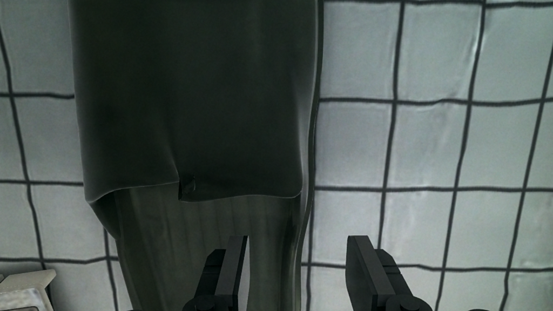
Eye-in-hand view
Depth estimate for pixel (319,47), please. (Unit: metres) Just the number.

0.183

Say the depth of pixel (310,20). (Unit: metres) Just the number.

0.168

Tell me the distance from the camera to pixel (131,264). (Unit: metres) Just the number.

0.197

What's the depth of pixel (253,154) in this frame in metres? Just the number.

0.146

